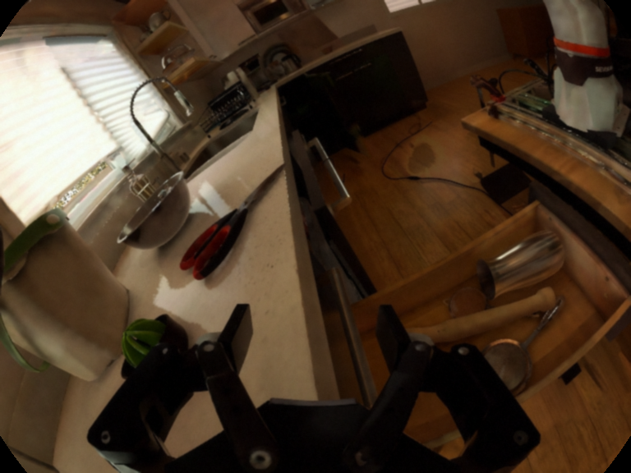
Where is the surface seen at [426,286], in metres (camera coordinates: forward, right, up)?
(0.418, 0.196, -0.087)

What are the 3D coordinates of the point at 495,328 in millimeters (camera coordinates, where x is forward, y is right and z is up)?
(342, 306, -157)

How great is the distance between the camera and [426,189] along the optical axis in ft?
5.031

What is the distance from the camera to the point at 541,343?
27.6 centimetres

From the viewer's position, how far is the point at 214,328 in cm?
21.7

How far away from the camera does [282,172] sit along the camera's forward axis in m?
0.380

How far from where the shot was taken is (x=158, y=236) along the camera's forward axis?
407 millimetres

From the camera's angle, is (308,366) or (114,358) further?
(114,358)

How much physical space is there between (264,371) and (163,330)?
0.126 metres

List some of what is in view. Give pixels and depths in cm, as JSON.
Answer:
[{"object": "scissors", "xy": [201, 252], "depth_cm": 29.9}, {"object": "compost bin", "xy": [77, 315], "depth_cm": 22.2}, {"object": "silver bowl", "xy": [159, 218], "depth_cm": 39.0}, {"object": "wooden rolling pin", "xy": [474, 324], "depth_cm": 33.8}, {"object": "shiny metal container", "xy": [524, 268], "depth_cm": 31.1}]

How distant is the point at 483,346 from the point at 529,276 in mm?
137

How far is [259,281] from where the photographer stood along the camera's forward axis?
0.758ft

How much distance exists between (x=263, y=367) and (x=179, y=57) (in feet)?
6.388

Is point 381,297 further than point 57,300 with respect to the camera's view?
Yes

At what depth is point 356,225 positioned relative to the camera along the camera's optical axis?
1.634 m

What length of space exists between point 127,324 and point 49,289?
150mm

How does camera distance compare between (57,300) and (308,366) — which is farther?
(57,300)

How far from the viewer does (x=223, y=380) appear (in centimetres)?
7.2
